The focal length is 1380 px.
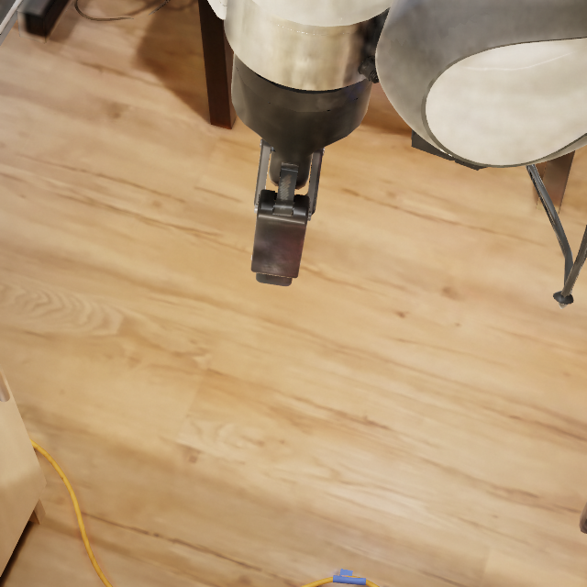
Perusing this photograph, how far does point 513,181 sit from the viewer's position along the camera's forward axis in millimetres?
2168

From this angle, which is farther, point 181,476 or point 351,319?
point 351,319

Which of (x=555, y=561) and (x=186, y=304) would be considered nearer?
(x=555, y=561)

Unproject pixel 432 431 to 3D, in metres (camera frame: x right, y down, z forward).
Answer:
(0.195, 0.194, 1.943)

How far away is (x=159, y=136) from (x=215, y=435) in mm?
541

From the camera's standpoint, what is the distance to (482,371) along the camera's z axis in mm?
1991

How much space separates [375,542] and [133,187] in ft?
2.27

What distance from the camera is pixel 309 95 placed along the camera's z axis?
2.282ft

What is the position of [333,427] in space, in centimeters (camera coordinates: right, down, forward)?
(5.6, 18.9, 194.7)

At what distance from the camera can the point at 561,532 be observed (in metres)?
1.86

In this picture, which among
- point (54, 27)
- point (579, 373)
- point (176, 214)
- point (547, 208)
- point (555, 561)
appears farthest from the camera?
point (54, 27)

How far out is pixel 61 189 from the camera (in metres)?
2.17

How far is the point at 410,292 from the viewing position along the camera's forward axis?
2.06 m

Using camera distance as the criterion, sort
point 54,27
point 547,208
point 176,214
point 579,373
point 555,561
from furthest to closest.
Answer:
point 54,27
point 176,214
point 579,373
point 555,561
point 547,208

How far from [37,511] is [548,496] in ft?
2.27

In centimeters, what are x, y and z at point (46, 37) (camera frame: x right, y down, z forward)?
(-41.4, -43.0, 232.0)

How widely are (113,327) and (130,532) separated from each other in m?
0.32

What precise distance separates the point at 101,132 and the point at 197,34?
0.26 meters

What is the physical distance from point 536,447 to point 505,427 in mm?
50

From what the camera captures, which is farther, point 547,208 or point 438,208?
point 438,208

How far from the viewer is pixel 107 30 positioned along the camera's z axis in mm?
2341

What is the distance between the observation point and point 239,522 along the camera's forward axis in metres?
1.88

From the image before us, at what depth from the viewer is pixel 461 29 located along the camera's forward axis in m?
0.53
